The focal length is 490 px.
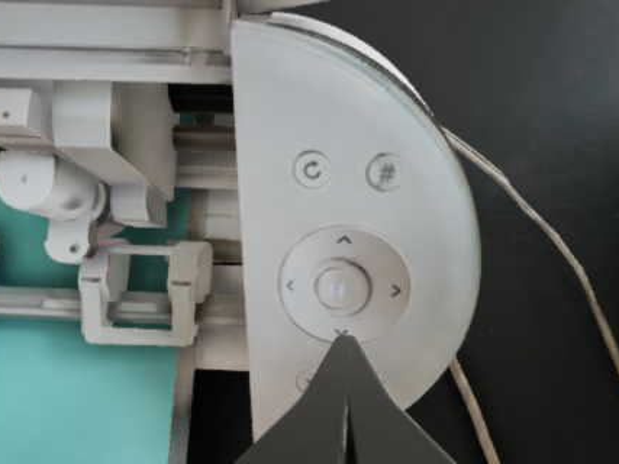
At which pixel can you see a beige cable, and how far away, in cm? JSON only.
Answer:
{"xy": [454, 370], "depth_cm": 20.7}

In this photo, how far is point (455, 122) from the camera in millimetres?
233

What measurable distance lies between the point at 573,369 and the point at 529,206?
3.01 inches

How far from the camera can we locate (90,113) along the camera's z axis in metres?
0.139

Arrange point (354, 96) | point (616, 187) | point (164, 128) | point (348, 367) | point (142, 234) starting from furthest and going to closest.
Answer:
point (616, 187), point (142, 234), point (164, 128), point (354, 96), point (348, 367)

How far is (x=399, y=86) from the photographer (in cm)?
12.3

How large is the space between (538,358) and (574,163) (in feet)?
0.309

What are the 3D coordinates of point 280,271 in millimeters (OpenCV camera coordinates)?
(-8, 12, 142)

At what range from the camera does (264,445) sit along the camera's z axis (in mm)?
64

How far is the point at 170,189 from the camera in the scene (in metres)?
0.186

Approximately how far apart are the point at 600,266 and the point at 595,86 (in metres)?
0.088

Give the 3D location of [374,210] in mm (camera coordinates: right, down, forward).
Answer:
(18, -6, 132)

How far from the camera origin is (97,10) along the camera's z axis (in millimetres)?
134

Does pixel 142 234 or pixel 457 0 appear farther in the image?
pixel 457 0

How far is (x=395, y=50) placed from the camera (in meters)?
0.240

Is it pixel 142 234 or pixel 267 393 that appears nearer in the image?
pixel 267 393

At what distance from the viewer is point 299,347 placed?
0.153 metres

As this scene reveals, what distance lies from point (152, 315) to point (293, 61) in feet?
0.364
